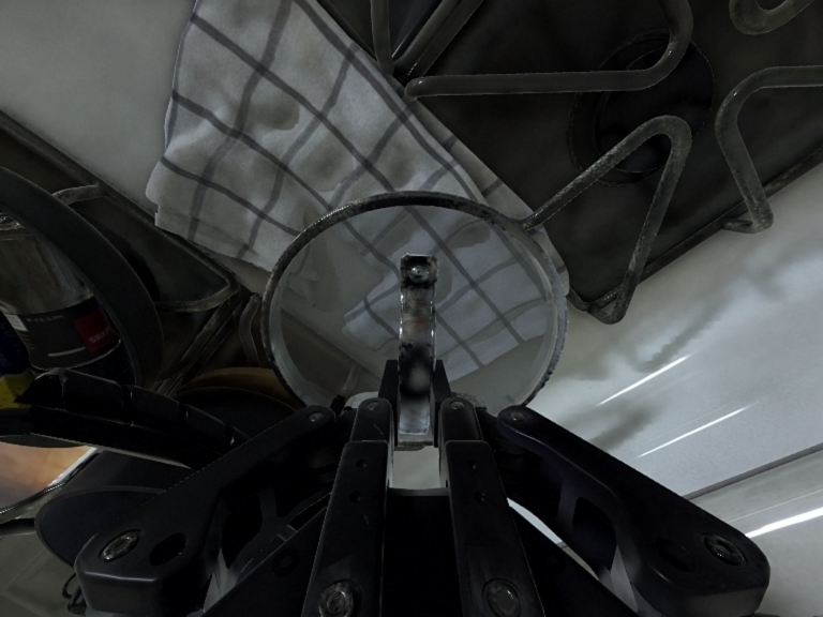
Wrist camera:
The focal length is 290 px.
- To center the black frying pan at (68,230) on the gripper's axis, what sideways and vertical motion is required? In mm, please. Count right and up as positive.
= (-178, 72)
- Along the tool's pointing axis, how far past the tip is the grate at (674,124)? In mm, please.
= 34
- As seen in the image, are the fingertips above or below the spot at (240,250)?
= below
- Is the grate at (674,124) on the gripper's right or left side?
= right
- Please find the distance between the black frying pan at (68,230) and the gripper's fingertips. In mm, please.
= 193
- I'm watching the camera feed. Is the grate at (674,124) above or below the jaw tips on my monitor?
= above
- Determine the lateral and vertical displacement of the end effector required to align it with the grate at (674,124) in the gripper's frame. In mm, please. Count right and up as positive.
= (132, 124)
